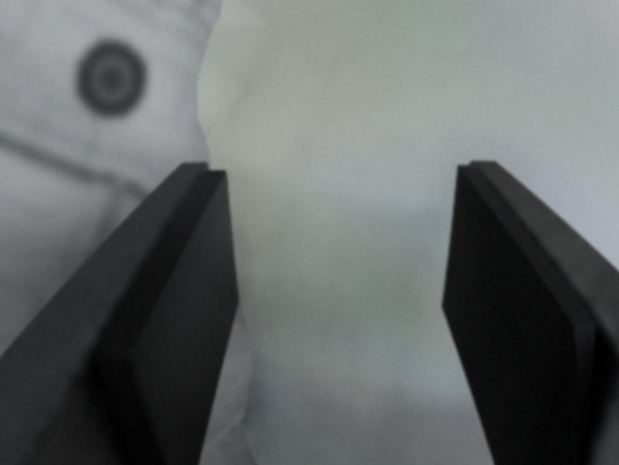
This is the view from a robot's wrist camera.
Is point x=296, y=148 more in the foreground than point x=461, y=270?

No

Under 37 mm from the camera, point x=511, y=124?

No

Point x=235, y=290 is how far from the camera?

77 mm

